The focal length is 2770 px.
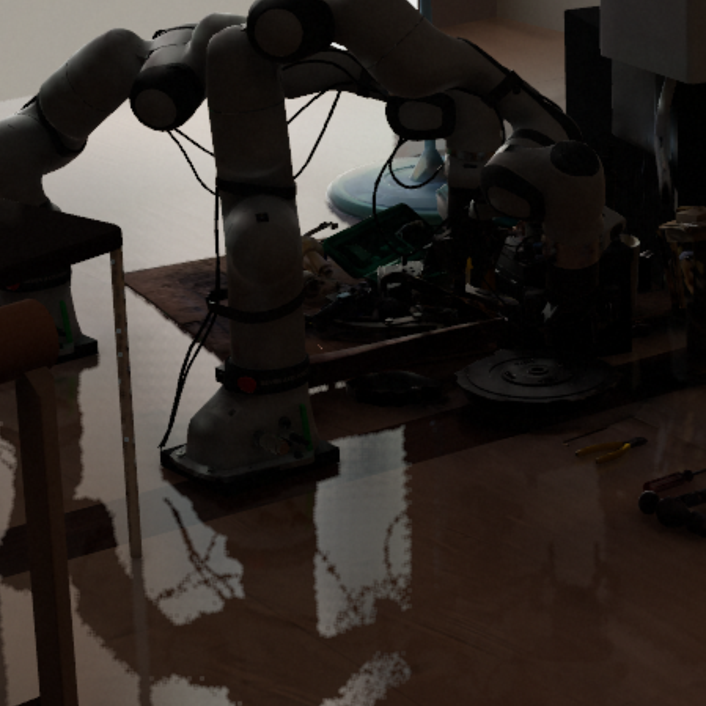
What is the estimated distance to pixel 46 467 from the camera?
291.9cm

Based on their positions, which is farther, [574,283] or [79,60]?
[79,60]

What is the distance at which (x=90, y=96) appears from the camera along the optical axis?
4337 millimetres

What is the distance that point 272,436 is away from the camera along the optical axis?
3991mm

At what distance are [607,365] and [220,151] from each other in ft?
2.521

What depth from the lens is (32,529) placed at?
119.76 inches

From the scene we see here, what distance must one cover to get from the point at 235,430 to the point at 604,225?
60.8cm

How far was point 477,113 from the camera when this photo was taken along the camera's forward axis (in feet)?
13.668

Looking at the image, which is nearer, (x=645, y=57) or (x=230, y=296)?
(x=230, y=296)

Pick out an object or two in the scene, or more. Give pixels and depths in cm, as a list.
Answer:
- tall brownish cylinder (705, 255): 437.8 cm
- ball peen hammer (676, 518): 378.5 cm

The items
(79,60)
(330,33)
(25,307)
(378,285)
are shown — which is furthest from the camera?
(378,285)

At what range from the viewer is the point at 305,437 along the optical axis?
4056 mm

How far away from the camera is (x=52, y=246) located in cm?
356.7

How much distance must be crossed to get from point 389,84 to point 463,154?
365 millimetres

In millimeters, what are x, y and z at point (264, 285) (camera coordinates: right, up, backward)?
(-125, 96, -3920)

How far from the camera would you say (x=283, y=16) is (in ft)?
12.382

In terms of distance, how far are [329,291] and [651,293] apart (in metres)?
0.560

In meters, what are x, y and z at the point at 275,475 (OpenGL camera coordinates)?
(-0.112, -0.178, -4.022)
